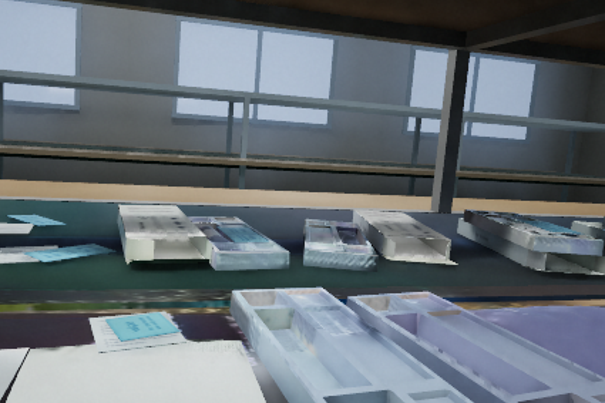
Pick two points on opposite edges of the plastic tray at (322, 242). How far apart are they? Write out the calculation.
Actual size ~ 10.0 cm
Edges: (303, 241), (372, 248)
Apparent size = sqrt((372 - 303)**2 + (248 - 241)**2) = 69 px
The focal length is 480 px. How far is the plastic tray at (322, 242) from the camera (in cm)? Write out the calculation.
Distance = focal length * actual size / apparent size = 480 * 10.0 / 69 = 69.6 cm
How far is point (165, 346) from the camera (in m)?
0.391
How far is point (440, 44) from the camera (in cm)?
118.5
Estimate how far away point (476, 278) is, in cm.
65.6
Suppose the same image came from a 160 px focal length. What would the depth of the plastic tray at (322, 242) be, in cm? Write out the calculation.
Distance = focal length * actual size / apparent size = 160 * 10.0 / 69 = 23.2 cm
